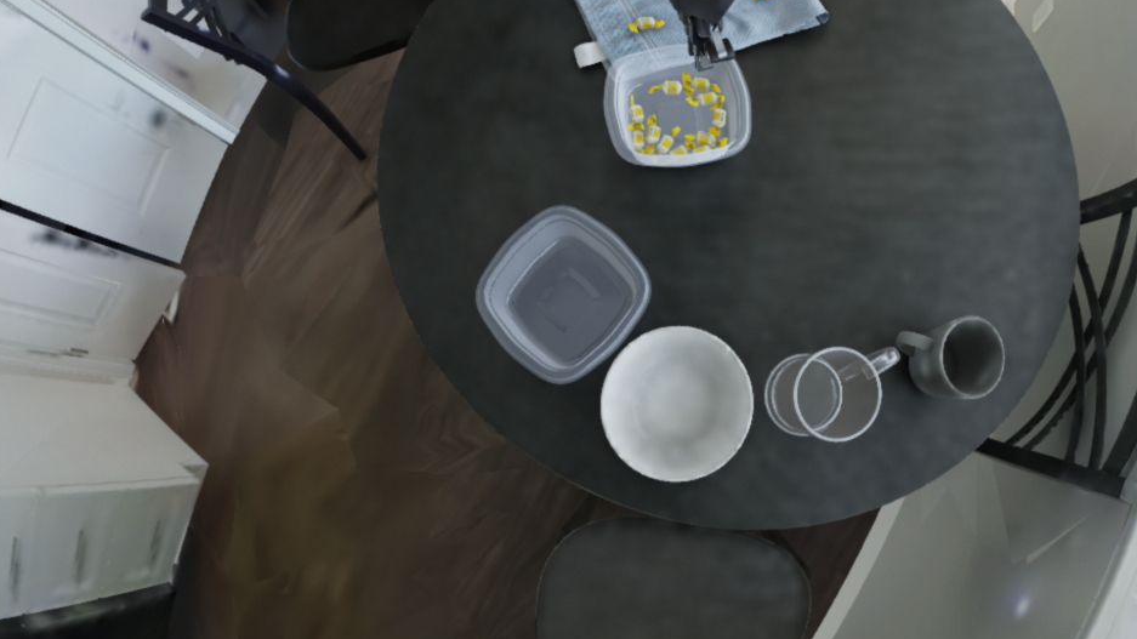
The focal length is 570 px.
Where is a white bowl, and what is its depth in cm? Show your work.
Pixel: (671, 433)
Endpoints: (677, 326), (677, 481)
Size in pixels = 481 - 326 = 155 px
Real size ≈ 16.3 cm
Distance from the camera = focal length · real size / size in pixels = 570 · 16.3 / 155 = 59.9 cm
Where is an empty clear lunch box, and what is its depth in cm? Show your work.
Pixel: (534, 296)
Endpoints: (506, 350), (618, 237)
Size in pixels = √((618 - 506)² + (350 - 237)²) = 159 px
Real size ≈ 18.0 cm
Distance from the camera = focal length · real size / size in pixels = 570 · 18.0 / 159 = 64.5 cm
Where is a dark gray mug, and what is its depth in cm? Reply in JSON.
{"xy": [975, 363], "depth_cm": 52.7}
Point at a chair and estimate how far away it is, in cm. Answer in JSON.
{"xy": [681, 631], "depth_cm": 82.6}
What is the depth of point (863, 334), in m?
0.610
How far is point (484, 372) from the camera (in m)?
0.696
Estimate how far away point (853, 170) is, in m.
0.650
